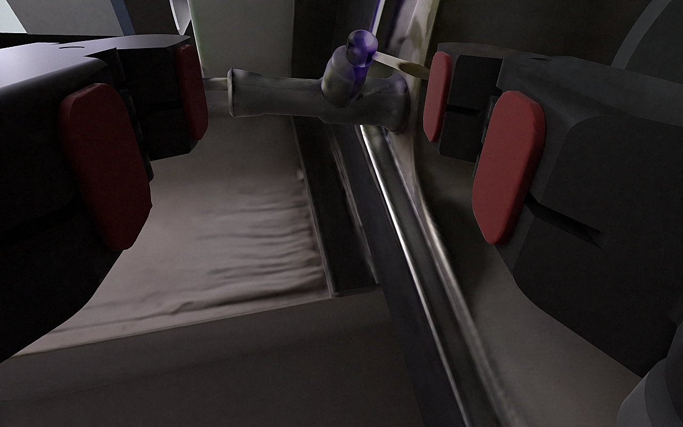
Question: Give an estimate of the distance between the surface at x=422, y=221 and the tap handle at x=364, y=46.
Answer: Approx. 4.9 inches.

Question: please estimate depth for the tap handle at x=364, y=46
Answer: Approx. 7.5 inches.

Question: Give the depth of the surface at x=582, y=41 relative to the camera.
Answer: Approx. 8.7 inches.

